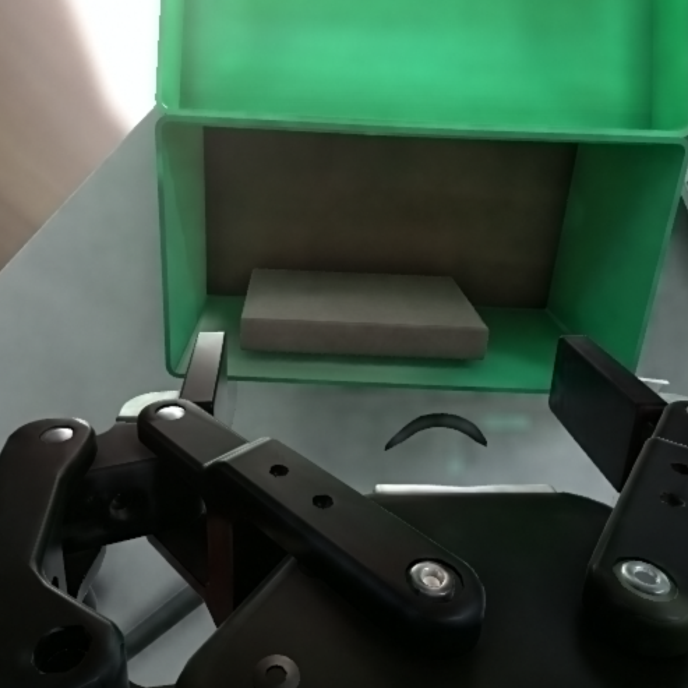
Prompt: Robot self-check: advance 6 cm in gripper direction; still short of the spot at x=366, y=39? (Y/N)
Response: N

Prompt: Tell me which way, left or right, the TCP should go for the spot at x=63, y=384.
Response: left

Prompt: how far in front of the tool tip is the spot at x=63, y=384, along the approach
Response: 75 mm

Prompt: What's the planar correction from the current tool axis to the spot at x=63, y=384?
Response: left by 120 mm / down by 50 mm

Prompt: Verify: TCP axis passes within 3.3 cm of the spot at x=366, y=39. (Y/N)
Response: N

